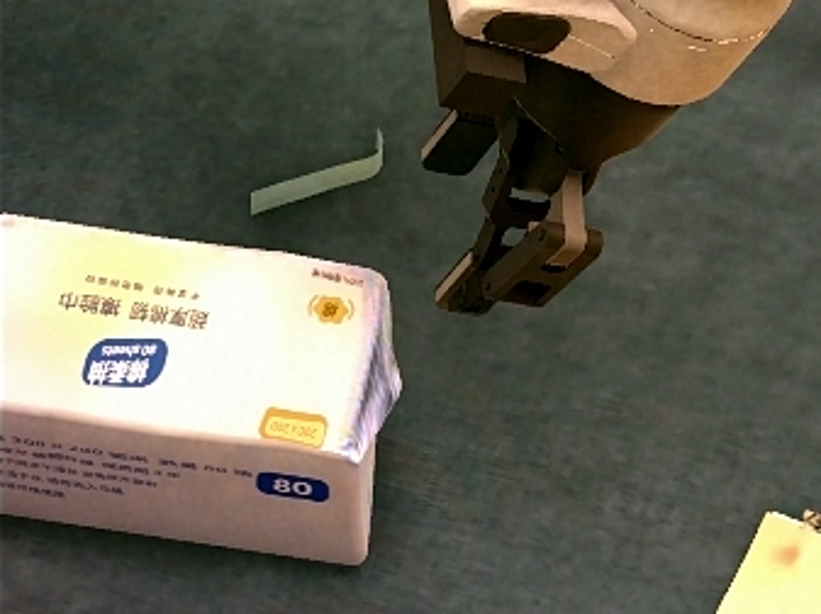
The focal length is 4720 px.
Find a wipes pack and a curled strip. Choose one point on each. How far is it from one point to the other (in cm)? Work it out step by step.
Wipes pack: at (101, 432), depth ≈ 194.7 cm
Curled strip: at (330, 176), depth ≈ 211.4 cm
Gap in the image plane ≈ 13.4 cm
Depth gap = 211.4 - 194.7 = 16.7 cm
Distance = √(gap in the image plane² + depth gap²) = √(13.4² + 16.7²) = 21.4 cm
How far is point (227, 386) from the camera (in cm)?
195.2
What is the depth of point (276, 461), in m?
1.949
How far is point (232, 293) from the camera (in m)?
1.977
